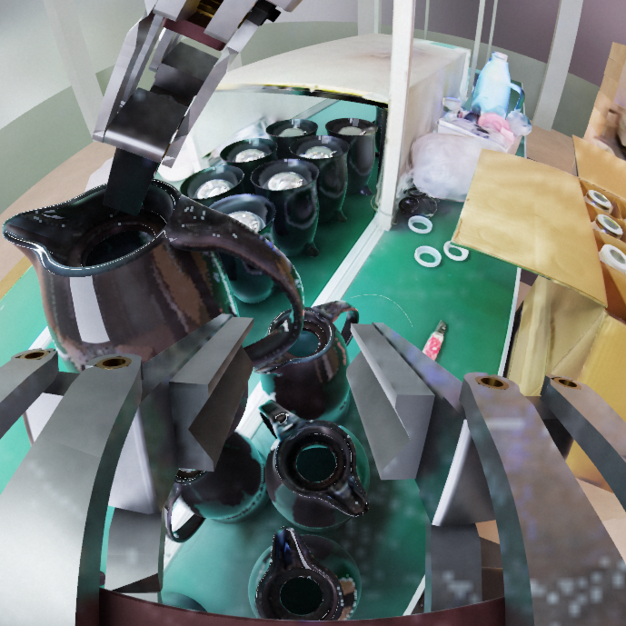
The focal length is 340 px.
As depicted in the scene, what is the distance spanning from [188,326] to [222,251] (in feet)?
0.13

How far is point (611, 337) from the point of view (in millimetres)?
305

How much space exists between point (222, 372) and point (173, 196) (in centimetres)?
11.9

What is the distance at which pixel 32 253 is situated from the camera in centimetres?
12.5

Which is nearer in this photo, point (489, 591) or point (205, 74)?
point (205, 74)

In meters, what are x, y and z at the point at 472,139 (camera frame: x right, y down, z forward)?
(0.451, -0.501, 0.821)

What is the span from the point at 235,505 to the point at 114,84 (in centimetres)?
38.9

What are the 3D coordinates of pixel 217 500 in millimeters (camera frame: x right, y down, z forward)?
(-99, 192, 308)

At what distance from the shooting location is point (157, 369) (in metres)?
0.06

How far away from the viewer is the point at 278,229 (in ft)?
2.15

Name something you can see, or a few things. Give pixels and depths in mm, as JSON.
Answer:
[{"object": "black kettle shell", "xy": [322, 503], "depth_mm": 277}]

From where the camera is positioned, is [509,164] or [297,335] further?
[509,164]

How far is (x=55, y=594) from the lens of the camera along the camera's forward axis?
0.01m

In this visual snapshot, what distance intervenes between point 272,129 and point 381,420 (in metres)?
0.89

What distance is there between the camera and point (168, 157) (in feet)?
0.33

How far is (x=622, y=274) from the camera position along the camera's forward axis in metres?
0.36

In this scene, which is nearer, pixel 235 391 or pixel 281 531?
pixel 235 391

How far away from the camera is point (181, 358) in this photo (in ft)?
0.22
